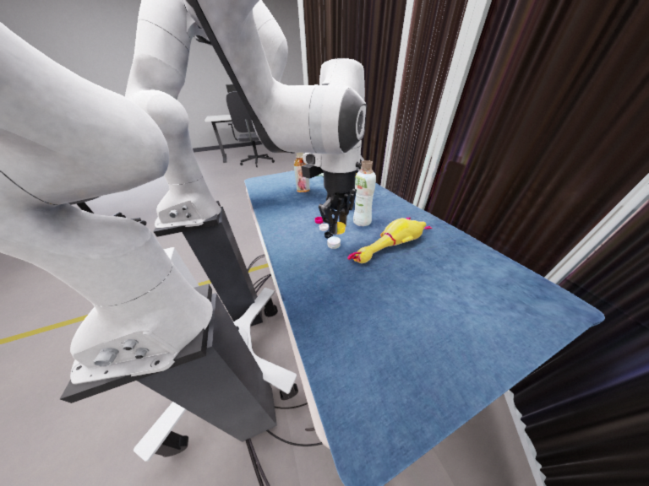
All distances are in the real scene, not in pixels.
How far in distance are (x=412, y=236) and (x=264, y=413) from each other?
787 mm

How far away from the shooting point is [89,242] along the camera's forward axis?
0.243m

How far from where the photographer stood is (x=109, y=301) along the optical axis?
280 millimetres

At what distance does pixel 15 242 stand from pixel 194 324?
0.248 m

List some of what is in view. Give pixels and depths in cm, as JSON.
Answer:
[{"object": "white bottle", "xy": [366, 171], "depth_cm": 60.1}, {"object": "yellow rubber chicken", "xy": [399, 231], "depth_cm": 58.3}]

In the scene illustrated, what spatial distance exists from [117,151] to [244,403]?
697mm

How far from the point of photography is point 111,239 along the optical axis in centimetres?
25.9

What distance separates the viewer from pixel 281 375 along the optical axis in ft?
2.640

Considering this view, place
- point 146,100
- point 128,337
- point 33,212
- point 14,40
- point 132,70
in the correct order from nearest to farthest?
point 14,40
point 33,212
point 128,337
point 146,100
point 132,70

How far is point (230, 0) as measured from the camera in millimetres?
161

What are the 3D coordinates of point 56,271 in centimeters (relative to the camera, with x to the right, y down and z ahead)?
(-32.2, 3.4, 23.8)

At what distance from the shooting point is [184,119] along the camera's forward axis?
1.788 ft

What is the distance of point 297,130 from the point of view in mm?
302

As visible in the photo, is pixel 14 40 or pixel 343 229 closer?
pixel 14 40

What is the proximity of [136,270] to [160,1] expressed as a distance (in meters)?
0.679

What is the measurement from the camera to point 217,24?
0.187 metres

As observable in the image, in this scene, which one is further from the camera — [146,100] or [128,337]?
[146,100]

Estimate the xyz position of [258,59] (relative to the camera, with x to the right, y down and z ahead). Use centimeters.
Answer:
(-8.2, -22.6, 24.4)
